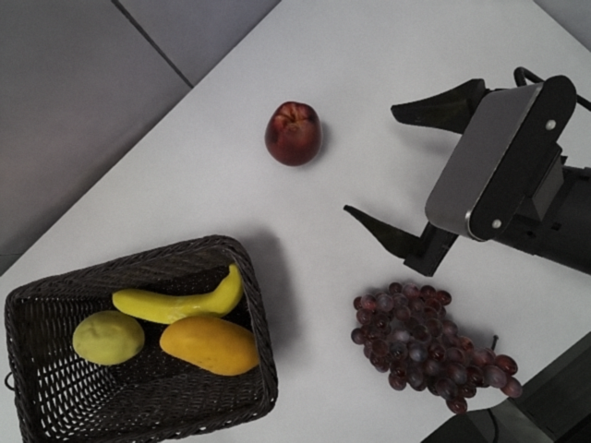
the pale yellow oval fruit @ x=91, y=340 depth from viewpoint	30.3 centimeters
which farther point x=331, y=170 vs the dark red fruit @ x=285, y=143	Point x=331, y=170
farther of point x=291, y=90 and the yellow orange mango @ x=210, y=346	Point x=291, y=90
point x=271, y=95 depth estimate	36.0 centimeters
point x=259, y=34 camera distance	36.5 centimeters
